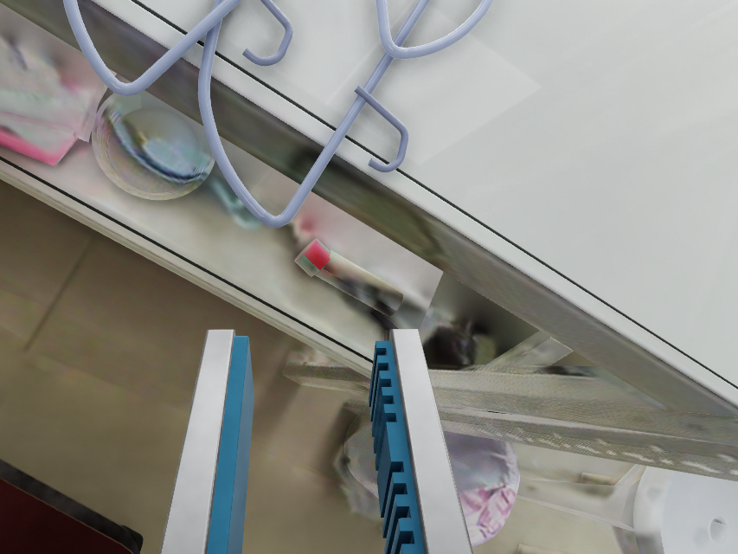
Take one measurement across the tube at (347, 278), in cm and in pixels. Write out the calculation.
Actual size: about 13.6 cm
Edges: (302, 250), (397, 309)
Apparent size = sqrt((397 - 302)^2 + (309 - 250)^2) = 112 px
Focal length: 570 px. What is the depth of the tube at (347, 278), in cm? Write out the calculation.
Distance = focal length * actual size / apparent size = 570 * 13.6 / 112 = 69.2 cm
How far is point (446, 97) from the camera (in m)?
0.275
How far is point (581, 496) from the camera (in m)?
1.013
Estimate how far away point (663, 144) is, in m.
0.317
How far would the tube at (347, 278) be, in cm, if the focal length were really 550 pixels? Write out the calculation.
Distance = focal length * actual size / apparent size = 550 * 13.6 / 112 = 66.8 cm
